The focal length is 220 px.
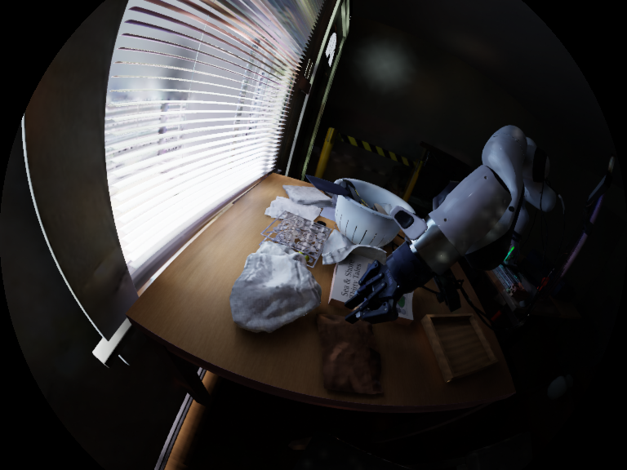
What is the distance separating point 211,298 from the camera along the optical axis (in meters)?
0.365

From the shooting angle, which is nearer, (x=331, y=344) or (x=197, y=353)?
(x=197, y=353)

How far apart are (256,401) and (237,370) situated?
2.468 feet

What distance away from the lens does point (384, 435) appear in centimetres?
62.0

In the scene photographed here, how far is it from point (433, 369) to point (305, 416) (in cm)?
74.9

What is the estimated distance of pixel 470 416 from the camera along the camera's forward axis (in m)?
0.764

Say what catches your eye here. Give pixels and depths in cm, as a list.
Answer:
- wooden tray wall (435,340): 38.5 cm
- white crumpled cloth (275,288): 36.6 cm
- patterned napkin holder (321,231): 60.2 cm
- barrier post (332,136): 124.0 cm
- brown crumpled packet (357,367): 31.8 cm
- white paper towel (337,246): 59.3 cm

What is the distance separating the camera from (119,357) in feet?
0.879

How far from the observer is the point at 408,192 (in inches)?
57.88

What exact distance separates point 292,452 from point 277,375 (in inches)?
30.35

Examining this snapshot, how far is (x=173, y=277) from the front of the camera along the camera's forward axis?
1.212 feet

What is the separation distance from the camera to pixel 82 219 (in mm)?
162

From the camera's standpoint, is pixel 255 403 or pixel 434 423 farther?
pixel 255 403

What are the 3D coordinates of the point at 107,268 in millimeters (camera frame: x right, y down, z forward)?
(-320, 51, 225)

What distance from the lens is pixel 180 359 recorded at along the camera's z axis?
0.391 metres

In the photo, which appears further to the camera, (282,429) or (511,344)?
(511,344)

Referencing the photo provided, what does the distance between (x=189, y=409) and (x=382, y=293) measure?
97.3 centimetres

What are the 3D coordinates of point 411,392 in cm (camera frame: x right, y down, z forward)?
(17.6, 28.6, 29.0)
